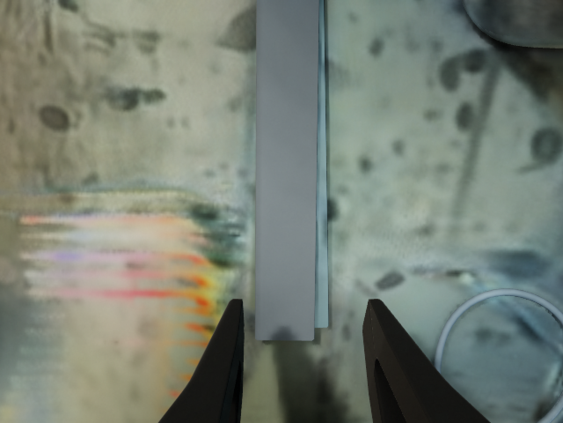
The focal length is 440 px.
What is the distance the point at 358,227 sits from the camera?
0.143 m

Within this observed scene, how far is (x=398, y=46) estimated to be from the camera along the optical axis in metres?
0.139

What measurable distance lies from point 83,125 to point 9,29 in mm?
37

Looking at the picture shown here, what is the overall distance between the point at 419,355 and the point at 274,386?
0.216ft

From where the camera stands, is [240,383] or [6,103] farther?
[6,103]

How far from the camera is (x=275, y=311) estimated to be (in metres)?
0.140

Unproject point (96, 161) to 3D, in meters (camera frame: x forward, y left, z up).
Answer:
(0.139, 0.059, 0.016)

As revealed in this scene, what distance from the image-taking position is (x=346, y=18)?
0.138 metres

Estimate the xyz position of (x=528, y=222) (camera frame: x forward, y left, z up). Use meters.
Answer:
(0.144, -0.079, -0.004)

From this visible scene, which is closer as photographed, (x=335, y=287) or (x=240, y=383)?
(x=240, y=383)

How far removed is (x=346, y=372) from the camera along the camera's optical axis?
146 millimetres

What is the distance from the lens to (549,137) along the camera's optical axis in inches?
5.61

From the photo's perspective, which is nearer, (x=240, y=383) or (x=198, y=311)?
(x=240, y=383)

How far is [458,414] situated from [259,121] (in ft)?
0.304

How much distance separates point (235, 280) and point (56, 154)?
0.069 metres

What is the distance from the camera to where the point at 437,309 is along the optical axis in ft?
0.478

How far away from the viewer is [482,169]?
0.143 meters

